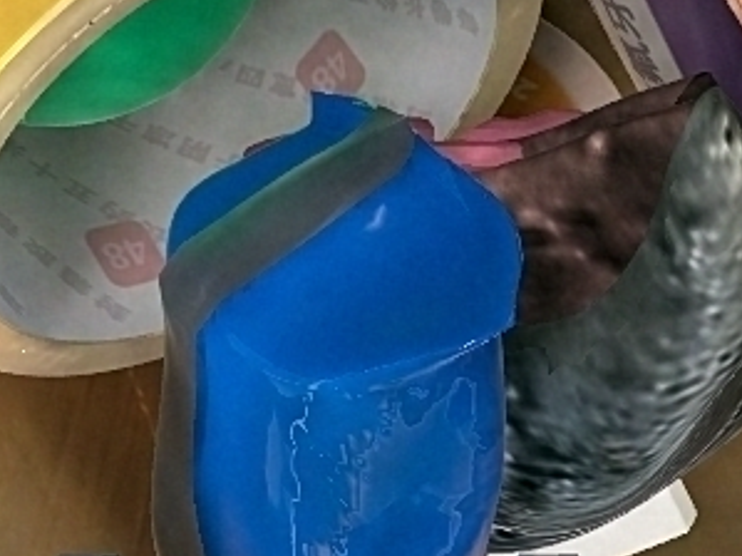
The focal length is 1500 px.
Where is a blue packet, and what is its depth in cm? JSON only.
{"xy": [385, 274], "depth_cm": 16.8}
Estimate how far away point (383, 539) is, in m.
0.182
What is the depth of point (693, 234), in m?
0.184
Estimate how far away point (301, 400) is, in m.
0.167
